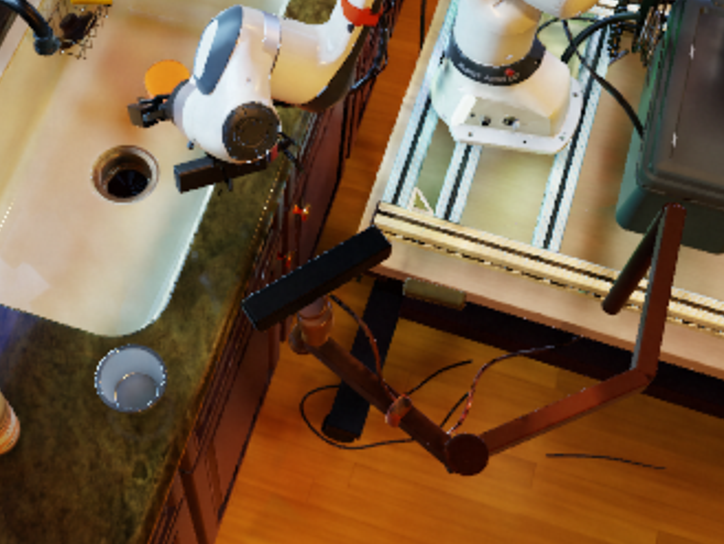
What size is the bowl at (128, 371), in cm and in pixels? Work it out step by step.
Real size ≈ 8.8 cm
Edge pixels: (116, 409), (147, 348)
Size in the image = √((147 - 116)² + (409 - 348)²) = 68 px
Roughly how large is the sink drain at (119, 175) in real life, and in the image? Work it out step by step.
Real size ≈ 11.0 cm
Edge pixels: (92, 175), (157, 175)
Size in the image = 157 - 92 = 65 px
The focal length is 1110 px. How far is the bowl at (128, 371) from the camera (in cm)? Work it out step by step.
Depth = focal length × real size / size in the image = 1110 × 8.8 / 68 = 143.6 cm
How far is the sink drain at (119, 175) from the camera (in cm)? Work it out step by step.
Depth = focal length × real size / size in the image = 1110 × 11.0 / 65 = 187.8 cm
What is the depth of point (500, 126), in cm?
162.4
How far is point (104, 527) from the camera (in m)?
1.367
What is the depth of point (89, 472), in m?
1.399
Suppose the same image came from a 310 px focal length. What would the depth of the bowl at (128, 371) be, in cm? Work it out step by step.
Depth = focal length × real size / size in the image = 310 × 8.8 / 68 = 40.1 cm
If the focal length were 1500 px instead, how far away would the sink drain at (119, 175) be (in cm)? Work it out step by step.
Depth = focal length × real size / size in the image = 1500 × 11.0 / 65 = 253.8 cm
